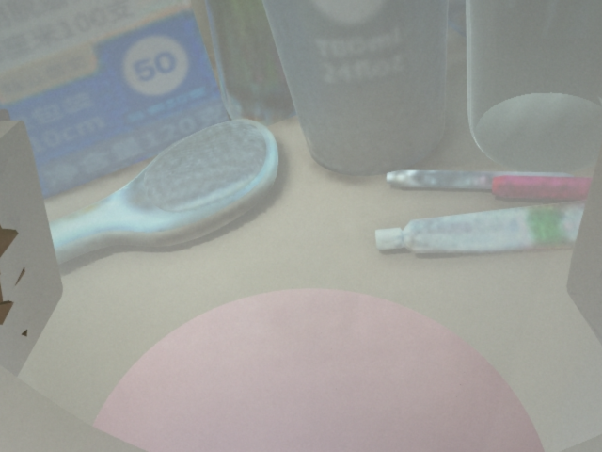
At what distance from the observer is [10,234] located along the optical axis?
6.0 cm

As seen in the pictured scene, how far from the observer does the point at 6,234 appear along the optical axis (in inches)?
2.34

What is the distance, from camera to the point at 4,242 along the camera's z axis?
0.059 m

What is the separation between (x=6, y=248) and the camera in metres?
0.060

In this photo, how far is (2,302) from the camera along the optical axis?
0.194 ft

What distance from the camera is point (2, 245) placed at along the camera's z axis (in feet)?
0.194
